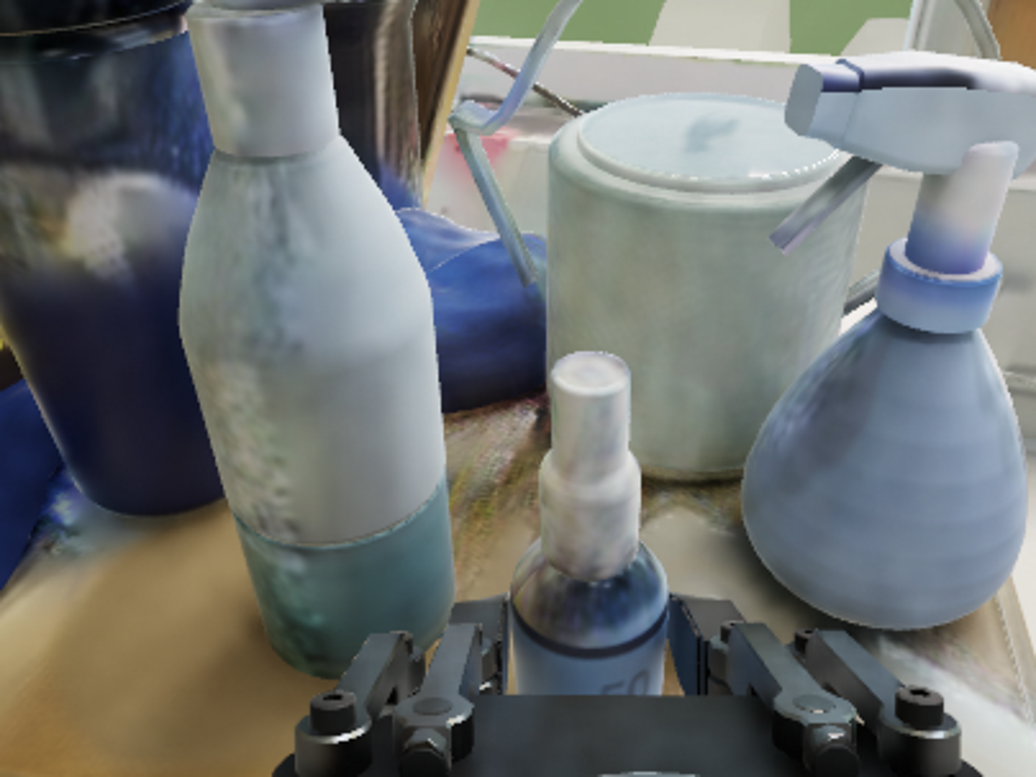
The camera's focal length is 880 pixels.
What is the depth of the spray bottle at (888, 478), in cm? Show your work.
Physical span ≈ 9.7 cm
Endpoints: (859, 625), (920, 328)
Span in pixels = √((920 − 859)² + (625 − 328)²) = 303 px
Depth = focal length × physical span / span in pixels = 880 × 9.7 / 303 = 28.2 cm
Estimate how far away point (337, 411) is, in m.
0.221
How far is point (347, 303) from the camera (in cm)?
21.1
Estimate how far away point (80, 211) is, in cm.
25.6
